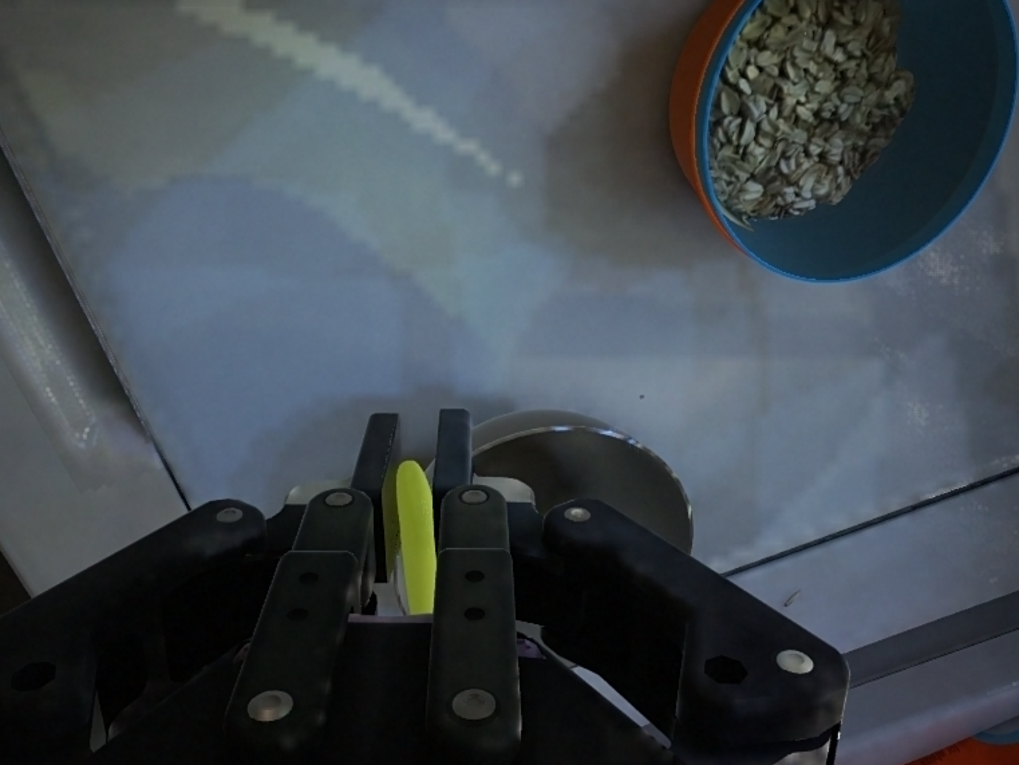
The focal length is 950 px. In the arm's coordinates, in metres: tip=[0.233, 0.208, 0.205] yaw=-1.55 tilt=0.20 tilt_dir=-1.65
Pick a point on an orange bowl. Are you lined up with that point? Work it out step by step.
Orange bowl: at (714, 16)
Spot straight below the gripper: (358, 239)
Gap right in the picture ~ 0.126 m
Gap up in the picture ~ 0.081 m
Picture right, in the arm's axes = (cos(yaw), sin(yaw)) = (cos(-1.55), sin(-1.55)) = (0.021, -1.000)
Picture up, in the arm's axes = (-sin(yaw), cos(yaw)) = (1.000, 0.021)
Move = gap right * picture right + gap up * picture up = 0.126 * (0.021, -1.000) + 0.081 * (1.000, 0.021) = (0.084, -0.124) m
New position = tip + move = (0.233, 0.208) + (0.084, -0.124) = (0.317, 0.084) m
Distance to move = sqrt(0.084**2 + (-0.124)**2) = 0.150 m
Lined up (within 0.02 m)? 0.150 >= 0.02, so no
